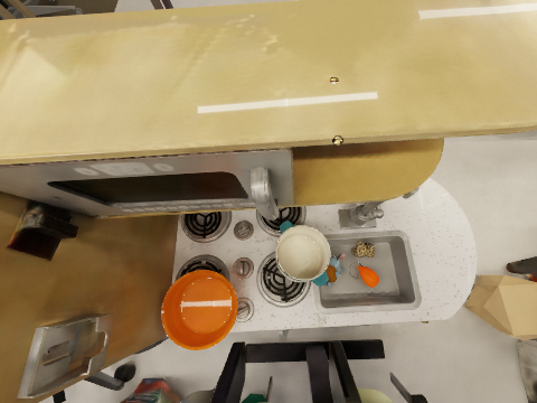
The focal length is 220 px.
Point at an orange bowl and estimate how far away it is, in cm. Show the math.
Pixel: (192, 321)
Opposite edges: (173, 283), (225, 336)
Span in the image = √((225 − 173)² + (336 − 283)²) = 74 px
Actual span ≈ 16.0 cm
Depth = focal length × actual span ÷ span in the image = 220 × 16.0 ÷ 74 = 47.6 cm
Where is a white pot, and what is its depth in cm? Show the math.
Pixel: (307, 255)
Opposite edges: (298, 282), (309, 226)
Span in the image = √((309 − 298)² + (282 − 226)²) = 57 px
Actual span ≈ 13.0 cm
Depth = focal length × actual span ÷ span in the image = 220 × 13.0 ÷ 57 = 50.2 cm
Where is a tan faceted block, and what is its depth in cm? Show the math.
Pixel: (529, 301)
Opposite edges: (508, 335), (521, 278)
Span in the image = √((521 − 508)² + (335 − 278)²) = 58 px
Actual span ≈ 23.5 cm
Depth = focal length × actual span ÷ span in the image = 220 × 23.5 ÷ 58 = 89.1 cm
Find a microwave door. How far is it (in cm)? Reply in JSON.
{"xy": [197, 186], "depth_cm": 26.1}
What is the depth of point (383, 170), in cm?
34.9
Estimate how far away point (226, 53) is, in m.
0.198
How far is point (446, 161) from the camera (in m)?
1.236
